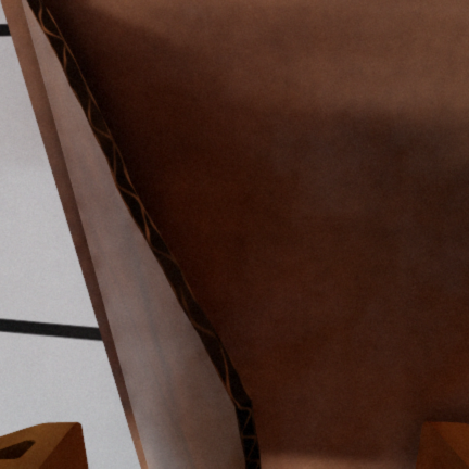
[request] Horizontally speaking, is the spot at pixel x=43, y=248 right of the tool tip?
[reply] No
[request] Looking at this photo, what's the depth of the spot at pixel x=43, y=248 in centimeters?
[reply] 19.5
